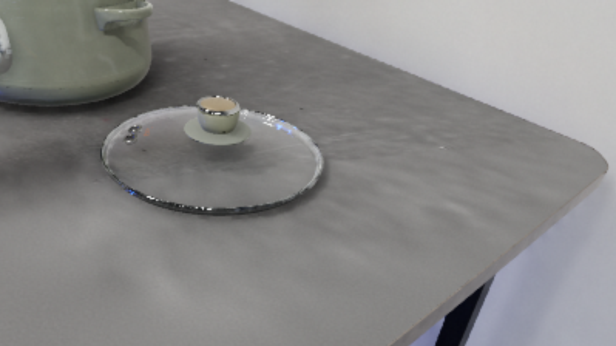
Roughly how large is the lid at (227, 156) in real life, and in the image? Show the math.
Actual span: about 23.4 cm
Edge pixels: (100, 156), (322, 156)
Span in pixels = 322 - 100 = 222 px
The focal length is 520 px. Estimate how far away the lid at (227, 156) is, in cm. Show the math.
Distance from the camera = focal length * actual span / span in pixels = 520 * 23.4 / 222 = 54.8 cm
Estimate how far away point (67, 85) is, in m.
0.596
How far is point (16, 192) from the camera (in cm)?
48.3
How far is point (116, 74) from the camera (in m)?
0.630
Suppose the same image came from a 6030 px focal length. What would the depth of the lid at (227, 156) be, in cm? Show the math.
Distance from the camera = focal length * actual span / span in pixels = 6030 * 23.4 / 222 = 635.6 cm
